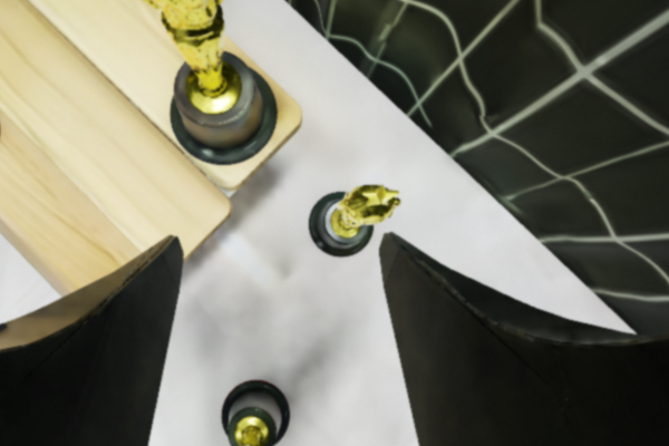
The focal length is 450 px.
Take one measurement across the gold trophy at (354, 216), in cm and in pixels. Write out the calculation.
Real size ≈ 4.5 cm
Edge pixels: (327, 194), (373, 232)
Size in pixels = sqrt((373 - 327)^2 + (232 - 194)^2) = 60 px
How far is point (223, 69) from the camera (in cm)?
17.9
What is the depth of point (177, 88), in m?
0.179
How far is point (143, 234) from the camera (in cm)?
24.7
